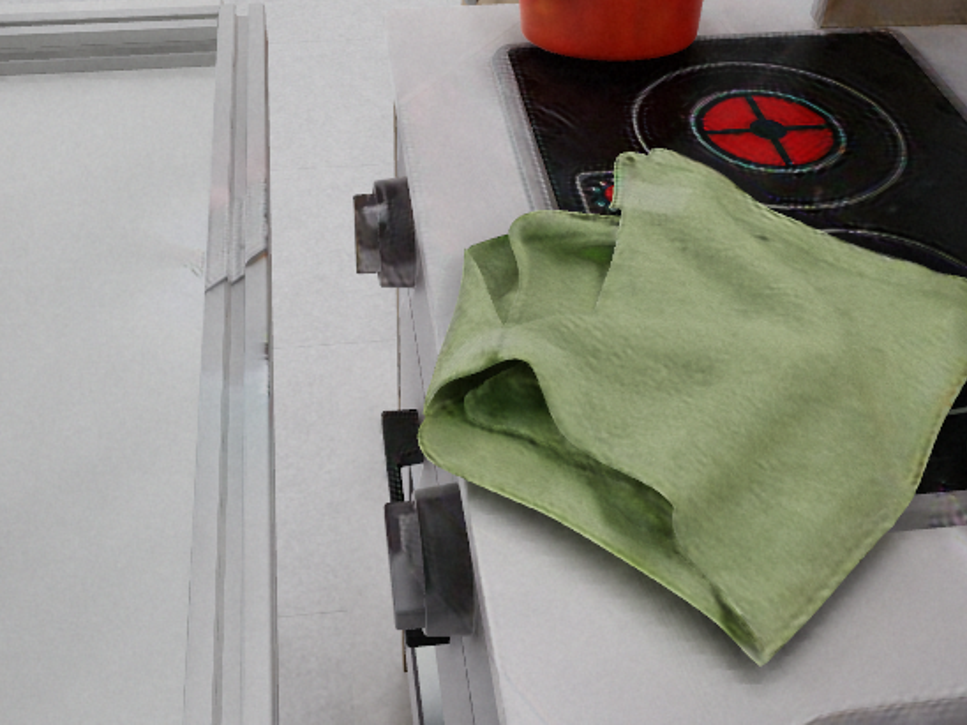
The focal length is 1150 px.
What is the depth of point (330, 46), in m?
1.57
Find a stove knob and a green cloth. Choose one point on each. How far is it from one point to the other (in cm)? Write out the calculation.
Stove knob: at (385, 203), depth ≈ 48.7 cm
Green cloth: at (789, 385), depth ≈ 33.3 cm
Difference in the image plane ≈ 14.2 cm
Depth difference = 48.7 - 33.3 = 15.4 cm
Total distance = √(difference in the image plane² + depth difference²) = √(14.2² + 15.4²) = 20.9 cm
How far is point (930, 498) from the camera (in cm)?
32.1
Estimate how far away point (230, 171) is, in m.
0.41
